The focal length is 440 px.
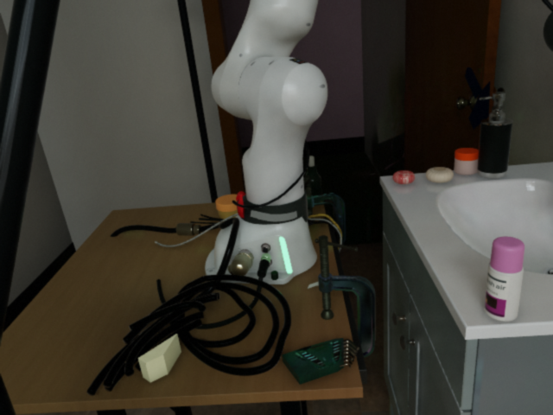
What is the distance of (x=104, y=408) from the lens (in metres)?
0.590

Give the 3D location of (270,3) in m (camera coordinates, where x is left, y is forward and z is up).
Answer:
(0.010, 0.685, 0.319)

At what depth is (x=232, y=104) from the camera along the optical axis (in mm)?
756

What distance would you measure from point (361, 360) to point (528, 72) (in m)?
1.049

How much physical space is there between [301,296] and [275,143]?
0.873 ft

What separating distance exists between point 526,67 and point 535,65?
0.046 meters

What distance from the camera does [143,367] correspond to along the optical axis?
0.603 m

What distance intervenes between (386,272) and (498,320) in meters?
0.603

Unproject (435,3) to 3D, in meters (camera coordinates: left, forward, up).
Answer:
(-0.639, 1.767, 0.824)

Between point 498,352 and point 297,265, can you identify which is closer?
point 498,352

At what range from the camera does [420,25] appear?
6.495ft

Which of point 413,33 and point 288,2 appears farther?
point 413,33

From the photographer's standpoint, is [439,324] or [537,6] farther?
[537,6]

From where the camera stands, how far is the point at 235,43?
2.424 ft

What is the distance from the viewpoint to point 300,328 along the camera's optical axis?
0.684 m

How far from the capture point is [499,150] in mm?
1001

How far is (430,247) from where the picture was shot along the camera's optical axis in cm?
76.7
